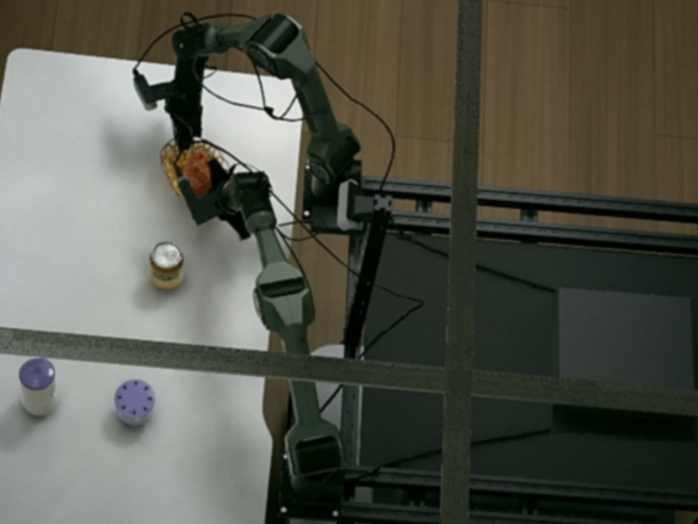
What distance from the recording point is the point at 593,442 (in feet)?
13.80

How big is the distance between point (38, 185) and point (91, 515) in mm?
694

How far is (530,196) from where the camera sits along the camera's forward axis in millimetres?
4420

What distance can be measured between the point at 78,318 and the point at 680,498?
1.18 meters

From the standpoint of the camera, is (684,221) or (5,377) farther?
(684,221)

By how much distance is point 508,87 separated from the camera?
17.990 feet

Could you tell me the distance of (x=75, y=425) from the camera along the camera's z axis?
13.598 ft

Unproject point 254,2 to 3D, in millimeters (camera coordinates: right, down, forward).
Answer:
(-232, -638, 5524)

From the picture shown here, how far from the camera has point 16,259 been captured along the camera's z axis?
429.1 centimetres

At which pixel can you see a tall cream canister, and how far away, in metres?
[32, 405], 4.106 metres

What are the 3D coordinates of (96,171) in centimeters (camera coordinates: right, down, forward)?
(-49.7, -17.8, 439.9)

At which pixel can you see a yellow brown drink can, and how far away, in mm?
(160, 277), 4239 mm

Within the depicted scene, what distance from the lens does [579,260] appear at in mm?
4385

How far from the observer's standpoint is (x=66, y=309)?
13.953 feet

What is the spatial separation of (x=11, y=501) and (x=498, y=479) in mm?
890

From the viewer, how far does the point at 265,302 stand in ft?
12.90

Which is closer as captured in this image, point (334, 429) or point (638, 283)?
point (334, 429)

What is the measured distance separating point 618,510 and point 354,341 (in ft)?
2.12
